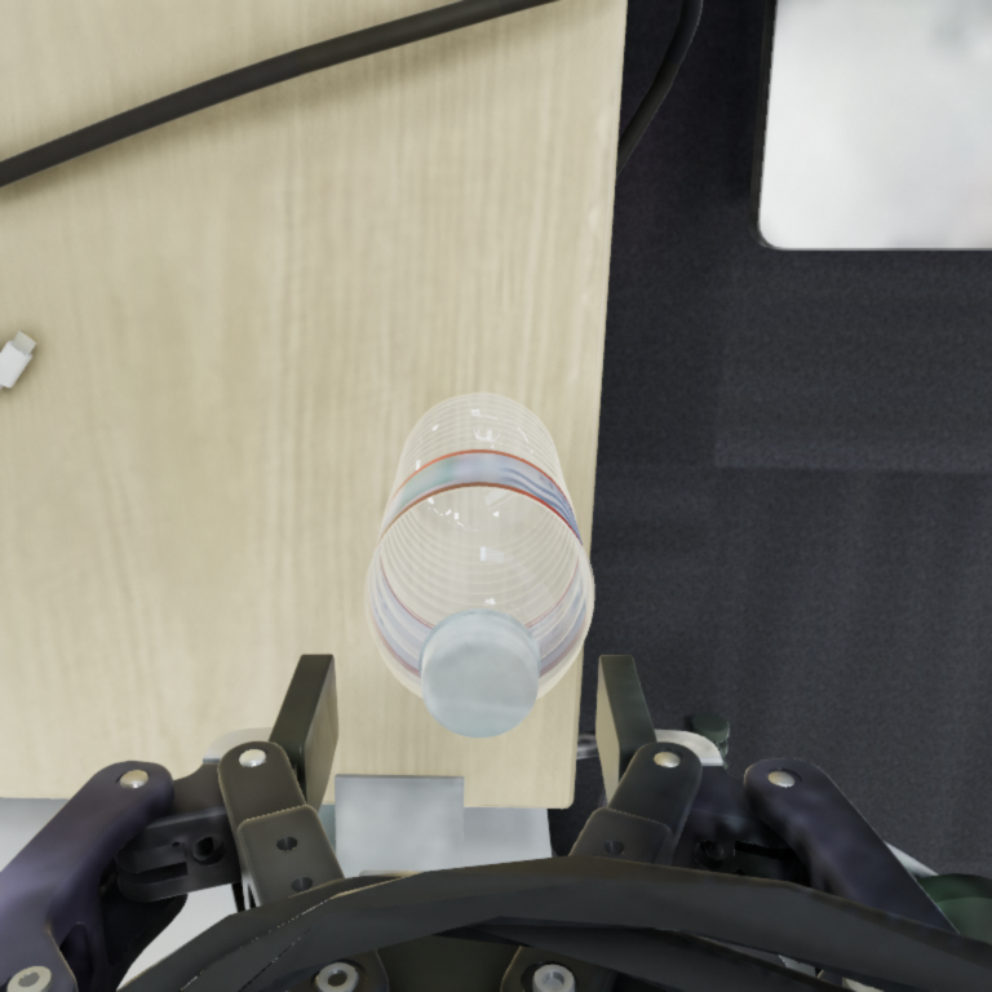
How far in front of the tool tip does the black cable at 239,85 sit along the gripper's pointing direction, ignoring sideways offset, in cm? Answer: 16.6
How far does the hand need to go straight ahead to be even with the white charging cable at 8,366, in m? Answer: 0.181
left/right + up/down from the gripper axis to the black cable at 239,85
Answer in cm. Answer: left 8.2, up 13.8
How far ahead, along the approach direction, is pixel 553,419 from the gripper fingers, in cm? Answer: 19.1
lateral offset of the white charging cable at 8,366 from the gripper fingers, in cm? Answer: left 18.5
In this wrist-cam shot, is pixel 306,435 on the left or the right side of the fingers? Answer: left
